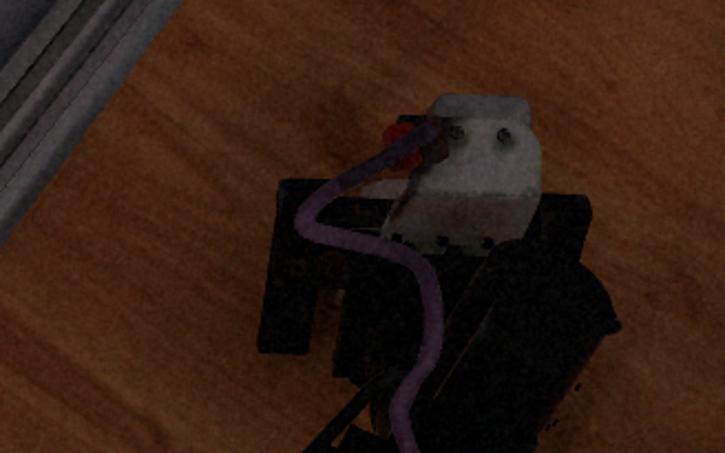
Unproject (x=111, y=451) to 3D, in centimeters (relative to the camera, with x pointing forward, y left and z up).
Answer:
(115.3, 11.8, -10.6)

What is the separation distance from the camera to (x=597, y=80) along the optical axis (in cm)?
124.5

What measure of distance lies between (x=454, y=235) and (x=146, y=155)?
203 millimetres

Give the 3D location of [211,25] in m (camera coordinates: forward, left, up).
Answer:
(1.223, 0.075, 0.100)

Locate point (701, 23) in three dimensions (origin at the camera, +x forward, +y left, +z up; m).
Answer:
(1.263, -0.174, 0.104)

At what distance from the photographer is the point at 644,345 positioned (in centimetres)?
120.8

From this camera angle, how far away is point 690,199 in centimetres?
123.4

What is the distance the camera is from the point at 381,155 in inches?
38.63

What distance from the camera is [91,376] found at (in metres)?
1.162

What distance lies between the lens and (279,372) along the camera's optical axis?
1176mm

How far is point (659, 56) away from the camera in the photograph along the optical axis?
1.254 m

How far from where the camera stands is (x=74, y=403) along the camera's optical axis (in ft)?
3.797

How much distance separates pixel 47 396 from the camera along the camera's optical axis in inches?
45.53
